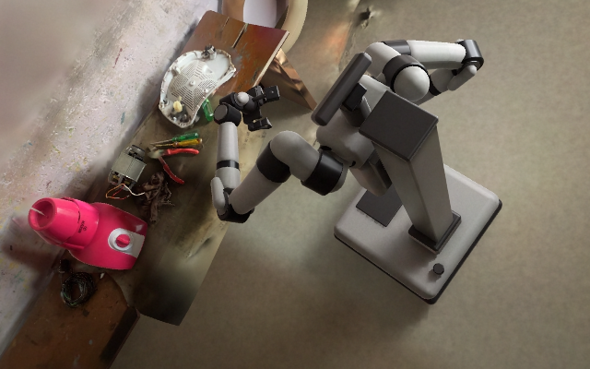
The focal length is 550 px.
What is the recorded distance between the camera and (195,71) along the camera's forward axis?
210.2 centimetres

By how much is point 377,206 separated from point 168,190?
2.624 ft

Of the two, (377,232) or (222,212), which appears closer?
(222,212)

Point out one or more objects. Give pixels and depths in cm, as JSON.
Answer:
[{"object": "electric motor", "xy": [122, 165], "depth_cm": 201.9}, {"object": "coiled power cord", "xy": [79, 303], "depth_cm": 200.5}, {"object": "white slotted plastic cover", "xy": [191, 77], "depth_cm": 209.4}, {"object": "red handled pliers", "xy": [159, 154], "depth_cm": 208.1}, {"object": "brown cloth rag", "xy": [152, 184], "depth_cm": 201.6}]

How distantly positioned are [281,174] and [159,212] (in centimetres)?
90.5

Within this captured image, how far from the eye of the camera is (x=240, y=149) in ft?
6.786

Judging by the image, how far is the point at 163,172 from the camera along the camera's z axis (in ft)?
6.786

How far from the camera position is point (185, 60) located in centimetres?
213.0

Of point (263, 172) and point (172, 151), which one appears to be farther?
point (172, 151)

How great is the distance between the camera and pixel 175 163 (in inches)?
81.25

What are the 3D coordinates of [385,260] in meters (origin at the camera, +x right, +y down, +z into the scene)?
(0.344, 0.288, 2.081)

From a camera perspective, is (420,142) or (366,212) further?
(366,212)

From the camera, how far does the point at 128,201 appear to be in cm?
208.0

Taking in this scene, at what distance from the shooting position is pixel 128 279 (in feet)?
6.509

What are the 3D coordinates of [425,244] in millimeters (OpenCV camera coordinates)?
(469, 214, 1973)

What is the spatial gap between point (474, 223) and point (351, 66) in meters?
1.104

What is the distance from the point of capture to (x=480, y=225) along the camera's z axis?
79.78 inches

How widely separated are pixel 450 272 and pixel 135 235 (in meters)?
1.154
